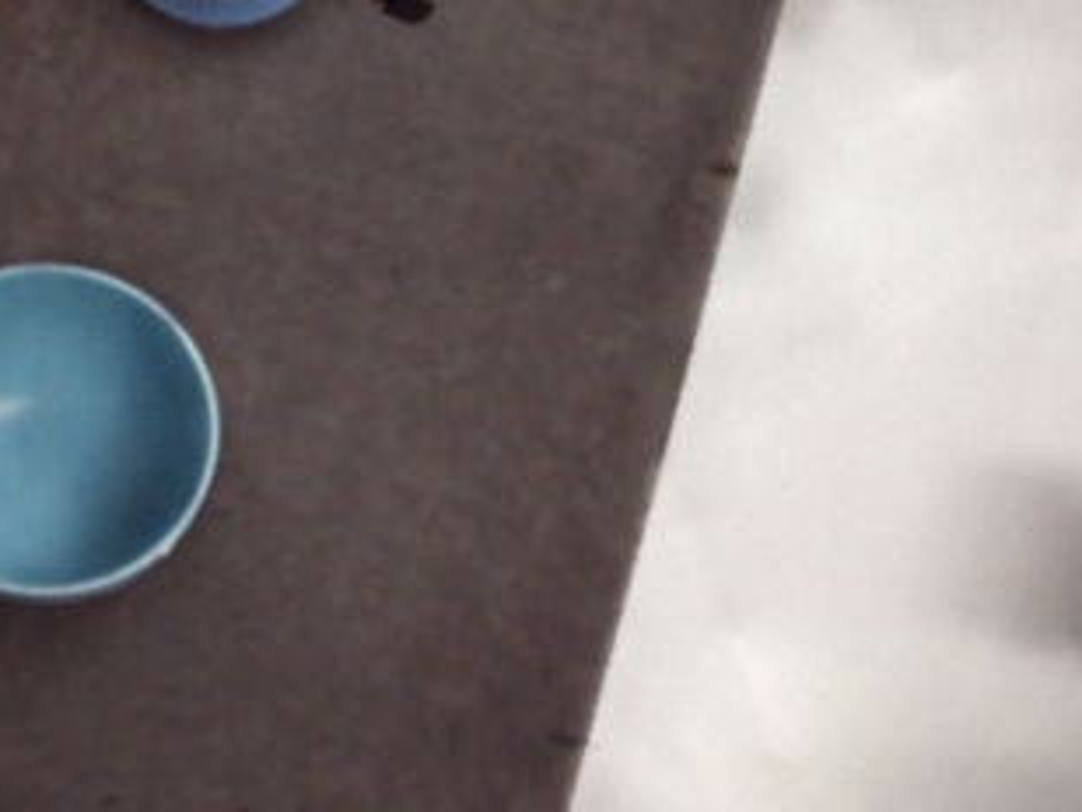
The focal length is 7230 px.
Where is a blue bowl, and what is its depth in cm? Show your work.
Position in the image: (61, 376)
Edges: (43, 263), (43, 601)
Size in the image = 601 − 263 = 338 px
True size ≈ 12.2 cm
Depth = focal length × true size ÷ size in the image = 7230 × 12.2 ÷ 338 = 261.0 cm
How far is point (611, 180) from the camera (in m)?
2.589
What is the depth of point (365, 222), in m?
2.580
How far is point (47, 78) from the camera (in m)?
2.595
